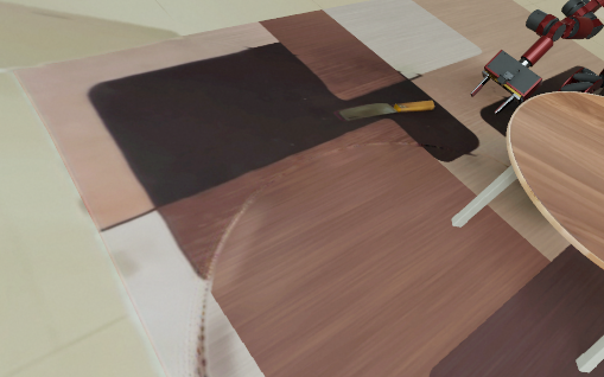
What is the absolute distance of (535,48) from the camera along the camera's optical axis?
4.104ft

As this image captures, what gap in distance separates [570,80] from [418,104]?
1.807ft

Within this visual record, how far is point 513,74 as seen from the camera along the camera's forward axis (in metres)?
1.268

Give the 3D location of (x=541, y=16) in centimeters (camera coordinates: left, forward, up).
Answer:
(-74.6, 126.4, 52.5)

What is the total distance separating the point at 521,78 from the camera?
1.254 metres

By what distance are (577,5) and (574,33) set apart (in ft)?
0.617

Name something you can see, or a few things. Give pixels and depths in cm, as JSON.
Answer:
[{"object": "knife", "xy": [383, 109], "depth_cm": 138.9}]

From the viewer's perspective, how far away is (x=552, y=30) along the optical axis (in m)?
1.238

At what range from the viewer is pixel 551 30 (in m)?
1.241

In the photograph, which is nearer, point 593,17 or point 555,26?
point 555,26

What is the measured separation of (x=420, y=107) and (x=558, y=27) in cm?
45.6

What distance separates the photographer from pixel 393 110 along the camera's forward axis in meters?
1.392

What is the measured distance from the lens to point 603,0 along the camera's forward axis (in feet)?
4.532

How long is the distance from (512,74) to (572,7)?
0.455m

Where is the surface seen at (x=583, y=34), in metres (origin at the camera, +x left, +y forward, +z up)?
(-0.943, 1.354, 0.506)

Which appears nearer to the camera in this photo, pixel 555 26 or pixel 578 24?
pixel 555 26

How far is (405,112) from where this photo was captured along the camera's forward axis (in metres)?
1.405
